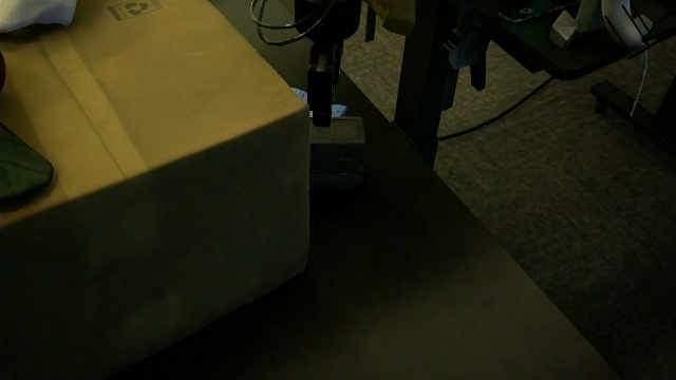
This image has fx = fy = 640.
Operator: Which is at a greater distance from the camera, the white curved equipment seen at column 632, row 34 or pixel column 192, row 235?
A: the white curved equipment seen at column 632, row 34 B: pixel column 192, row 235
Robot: A
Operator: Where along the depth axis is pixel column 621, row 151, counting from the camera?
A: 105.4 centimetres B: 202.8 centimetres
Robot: B
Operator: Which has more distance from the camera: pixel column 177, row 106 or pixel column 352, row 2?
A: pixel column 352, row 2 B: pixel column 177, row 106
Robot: A
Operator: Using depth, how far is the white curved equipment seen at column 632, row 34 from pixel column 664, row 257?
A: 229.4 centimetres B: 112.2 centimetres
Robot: B
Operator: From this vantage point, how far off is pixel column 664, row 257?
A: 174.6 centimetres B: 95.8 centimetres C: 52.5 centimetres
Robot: A
